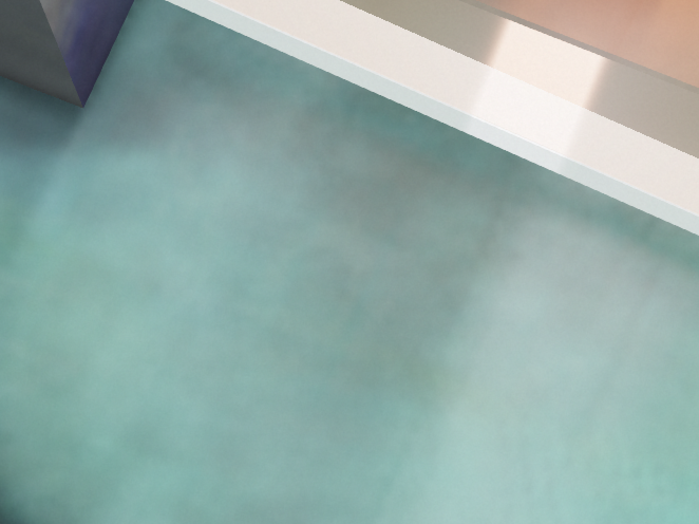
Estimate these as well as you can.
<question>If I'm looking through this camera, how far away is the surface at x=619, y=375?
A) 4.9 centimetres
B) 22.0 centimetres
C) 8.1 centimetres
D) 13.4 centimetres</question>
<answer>B</answer>
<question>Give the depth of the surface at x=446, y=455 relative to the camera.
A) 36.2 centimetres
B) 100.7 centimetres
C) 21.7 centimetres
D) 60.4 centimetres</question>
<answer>C</answer>
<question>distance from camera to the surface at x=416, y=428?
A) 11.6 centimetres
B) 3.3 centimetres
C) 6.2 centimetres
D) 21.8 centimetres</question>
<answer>D</answer>
